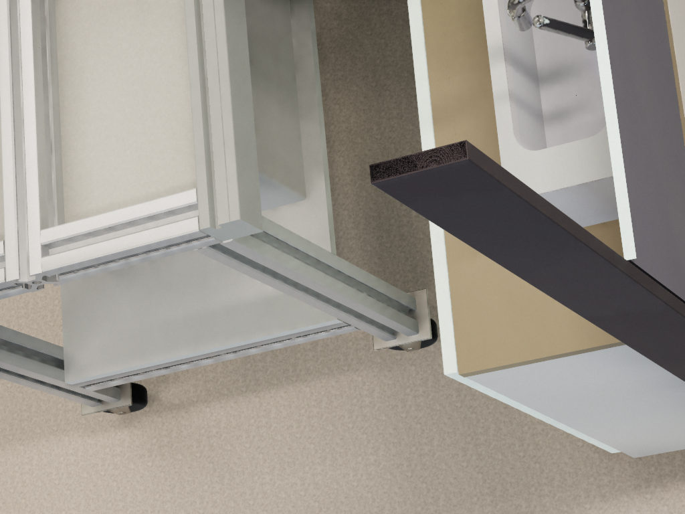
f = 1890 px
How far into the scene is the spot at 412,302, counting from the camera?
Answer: Somewhere near 193 centimetres.
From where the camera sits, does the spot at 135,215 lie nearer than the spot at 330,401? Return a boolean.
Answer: true
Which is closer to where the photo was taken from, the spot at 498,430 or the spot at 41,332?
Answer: I'd say the spot at 498,430.
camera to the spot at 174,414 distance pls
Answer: I'd estimate 214 centimetres.
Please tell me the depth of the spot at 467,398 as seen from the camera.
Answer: About 198 centimetres.
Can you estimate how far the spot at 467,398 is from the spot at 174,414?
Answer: Somewhere around 36 centimetres.
